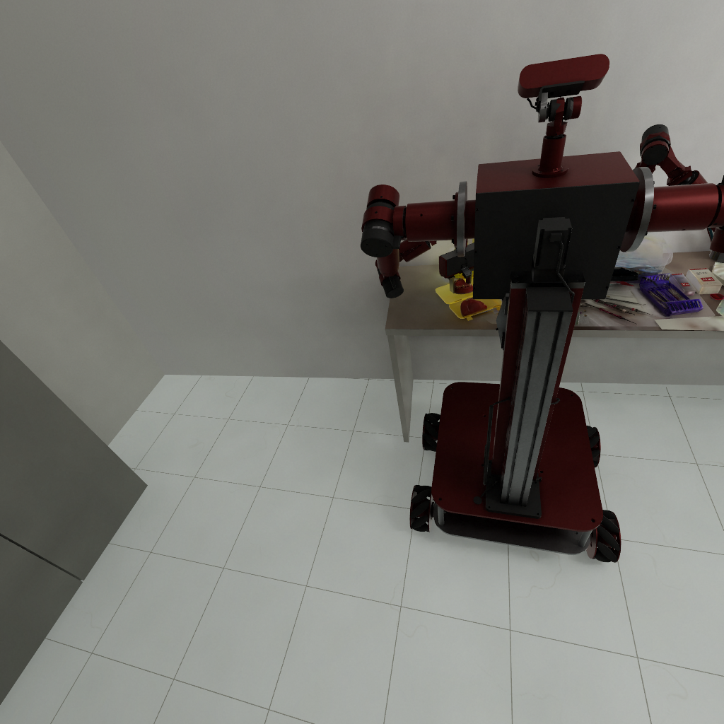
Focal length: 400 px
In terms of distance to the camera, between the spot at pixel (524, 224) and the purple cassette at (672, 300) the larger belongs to the purple cassette at (672, 300).
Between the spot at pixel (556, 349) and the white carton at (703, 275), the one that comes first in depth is the spot at pixel (556, 349).
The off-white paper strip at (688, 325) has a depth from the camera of 1.2 meters.
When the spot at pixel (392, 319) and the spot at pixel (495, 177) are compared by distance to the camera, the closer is the spot at pixel (495, 177).
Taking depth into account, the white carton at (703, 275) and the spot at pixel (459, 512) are 1.1 meters apart.
